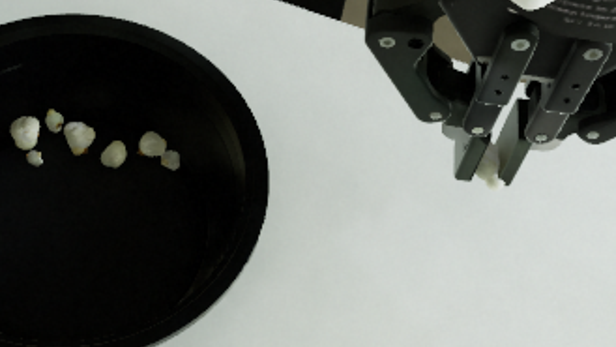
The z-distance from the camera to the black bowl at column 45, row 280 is 487 mm.
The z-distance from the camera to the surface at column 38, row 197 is 510 mm.
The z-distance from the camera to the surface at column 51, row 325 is 476 mm.
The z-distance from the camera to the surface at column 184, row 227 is 511 mm.
